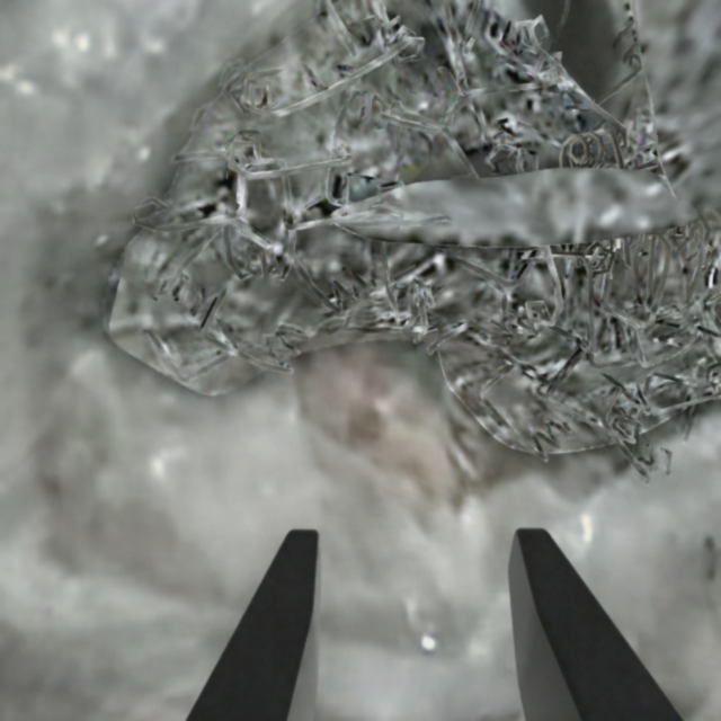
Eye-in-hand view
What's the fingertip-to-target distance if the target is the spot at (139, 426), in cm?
6.3 cm
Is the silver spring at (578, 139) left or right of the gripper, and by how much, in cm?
right by 3.2 cm
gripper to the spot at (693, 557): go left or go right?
right
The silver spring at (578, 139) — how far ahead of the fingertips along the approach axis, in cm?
7.1 cm
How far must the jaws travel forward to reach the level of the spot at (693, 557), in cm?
3.4 cm
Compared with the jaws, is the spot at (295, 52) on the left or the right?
left
